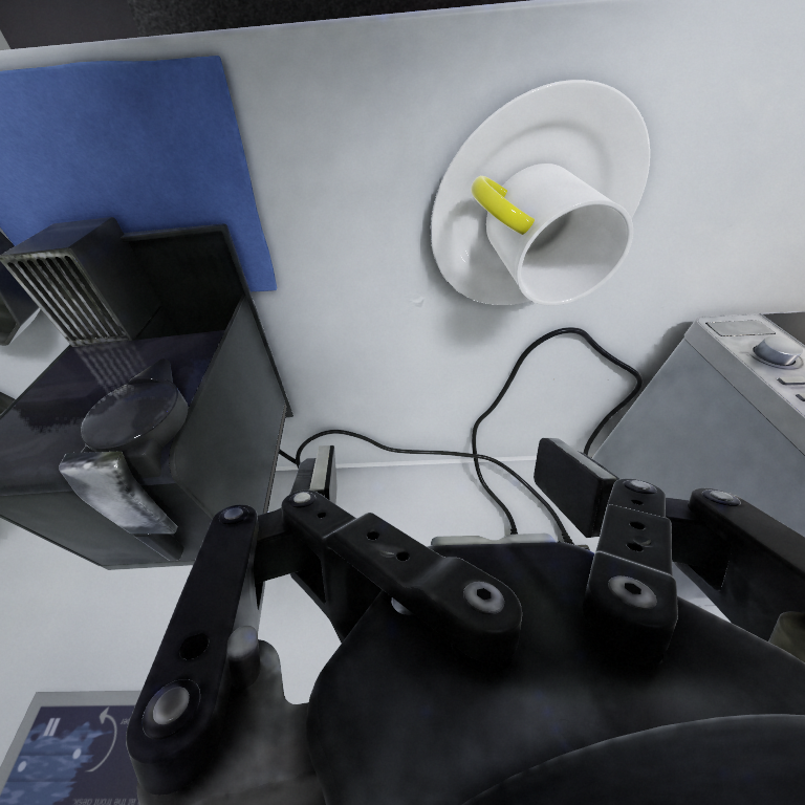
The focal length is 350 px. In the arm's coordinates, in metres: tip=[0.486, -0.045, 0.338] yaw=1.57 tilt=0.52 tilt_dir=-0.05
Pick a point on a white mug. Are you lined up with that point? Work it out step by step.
White mug: pixel (540, 221)
Going straight down, the gripper lands at: (389, 219)
Error right in the picture ≈ 0.102 m
Error up in the picture ≈ 0.033 m
Picture right, in the arm's axes = (cos(yaw), sin(yaw)) = (cos(1.57), sin(1.57)) = (0.001, 1.000)
Picture up, in the arm's axes = (-sin(yaw), cos(yaw)) = (-1.000, 0.001)
Move = error right × picture right + error up × picture up = 0.102 × (0.001, 1.000) + 0.033 × (-1.000, 0.001) = (-0.033, 0.102) m
New position = tip + move = (0.486, -0.045) + (-0.033, 0.102) = (0.453, 0.057) m
Length of the move = √((-0.033)² + 0.102²) = 0.107 m
Lined up (within 0.02 m)? 0.107 ≥ 0.02, so no
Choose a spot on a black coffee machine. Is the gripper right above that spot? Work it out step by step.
Black coffee machine: pixel (81, 465)
Going straight down, the gripper lands at: (389, 219)
Error right in the picture ≈ -0.206 m
Error up in the picture ≈ -0.052 m
Picture right, in the arm's axes = (cos(yaw), sin(yaw)) = (cos(1.57), sin(1.57)) = (0.001, 1.000)
Picture up, in the arm's axes = (-sin(yaw), cos(yaw)) = (-1.000, 0.001)
Move = error right × picture right + error up × picture up = -0.206 × (0.001, 1.000) + (-0.052) × (-1.000, 0.001) = (0.052, -0.206) m
New position = tip + move = (0.486, -0.045) + (0.052, -0.206) = (0.538, -0.251) m
Length of the move = √(0.052² + (-0.206)²) = 0.212 m
Lined up (within 0.02 m)? 0.212 ≥ 0.02, so no
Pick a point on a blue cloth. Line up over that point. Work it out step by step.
Blue cloth: pixel (53, 168)
Going straight down, the gripper lands at: (389, 219)
Error right in the picture ≈ -0.298 m
Error up in the picture ≈ 0.049 m
Picture right, in the arm's axes = (cos(yaw), sin(yaw)) = (cos(1.57), sin(1.57)) = (0.001, 1.000)
Picture up, in the arm's axes = (-sin(yaw), cos(yaw)) = (-1.000, 0.001)
Move = error right × picture right + error up × picture up = -0.298 × (0.001, 1.000) + 0.049 × (-1.000, 0.001) = (-0.049, -0.298) m
New position = tip + move = (0.486, -0.045) + (-0.049, -0.298) = (0.437, -0.343) m
Length of the move = √((-0.049)² + (-0.298)²) = 0.302 m
Lined up to begin with (within 0.02 m)? 0.302 ≥ 0.02, so no
